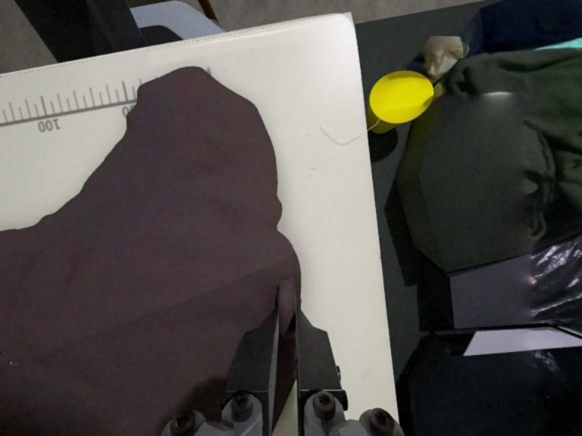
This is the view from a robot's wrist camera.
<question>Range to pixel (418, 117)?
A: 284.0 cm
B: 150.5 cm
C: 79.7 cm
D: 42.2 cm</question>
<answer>C</answer>
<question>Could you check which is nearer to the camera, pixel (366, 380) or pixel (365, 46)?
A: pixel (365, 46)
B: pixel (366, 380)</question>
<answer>B</answer>
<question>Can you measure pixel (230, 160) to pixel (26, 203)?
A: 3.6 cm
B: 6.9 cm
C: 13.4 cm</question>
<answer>C</answer>
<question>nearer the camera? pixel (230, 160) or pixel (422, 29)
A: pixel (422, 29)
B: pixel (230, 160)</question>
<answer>B</answer>
